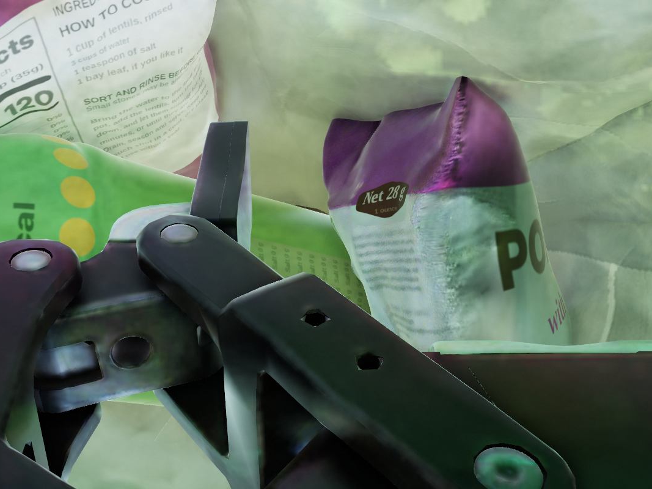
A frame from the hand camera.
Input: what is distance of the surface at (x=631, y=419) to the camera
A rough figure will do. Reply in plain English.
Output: The camera is 9 cm from the surface at (x=631, y=419).
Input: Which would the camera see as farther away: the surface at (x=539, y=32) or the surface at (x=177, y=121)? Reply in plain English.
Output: It would be the surface at (x=177, y=121).
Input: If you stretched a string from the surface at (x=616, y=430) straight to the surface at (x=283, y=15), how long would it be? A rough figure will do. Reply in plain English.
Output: Estimated: 14 cm.
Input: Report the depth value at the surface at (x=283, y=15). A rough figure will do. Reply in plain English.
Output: Estimated at 20 cm.
